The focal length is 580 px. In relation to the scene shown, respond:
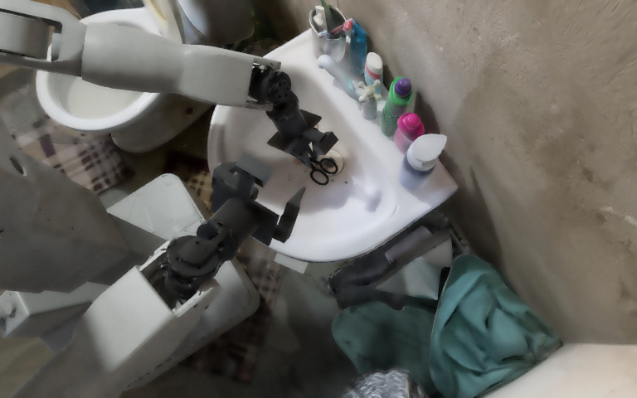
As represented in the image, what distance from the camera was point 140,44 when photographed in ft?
3.08

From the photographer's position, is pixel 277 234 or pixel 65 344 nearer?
pixel 277 234

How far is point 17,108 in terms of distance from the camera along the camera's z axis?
215.2 cm

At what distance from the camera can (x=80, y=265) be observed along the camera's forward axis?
1074mm

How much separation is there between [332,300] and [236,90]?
108.0 cm

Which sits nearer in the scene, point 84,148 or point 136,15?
point 136,15

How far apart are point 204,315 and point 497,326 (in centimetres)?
91.9

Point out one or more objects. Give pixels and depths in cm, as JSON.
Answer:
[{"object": "green cloth", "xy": [469, 319], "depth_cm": 107.9}]

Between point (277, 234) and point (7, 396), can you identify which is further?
point (7, 396)

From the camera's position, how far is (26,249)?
88.4cm

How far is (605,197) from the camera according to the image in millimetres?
657

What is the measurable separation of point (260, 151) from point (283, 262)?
2.483 feet

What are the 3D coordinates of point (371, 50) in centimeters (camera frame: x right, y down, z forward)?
(10.5, -29.1, 112.4)

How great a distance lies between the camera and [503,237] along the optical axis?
3.486 feet

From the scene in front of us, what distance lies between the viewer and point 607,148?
59.7 centimetres

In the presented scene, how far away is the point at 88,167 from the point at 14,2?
1267 mm

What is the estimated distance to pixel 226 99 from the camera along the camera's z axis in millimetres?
1006

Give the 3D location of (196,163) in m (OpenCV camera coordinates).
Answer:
(-0.435, -0.126, 2.058)
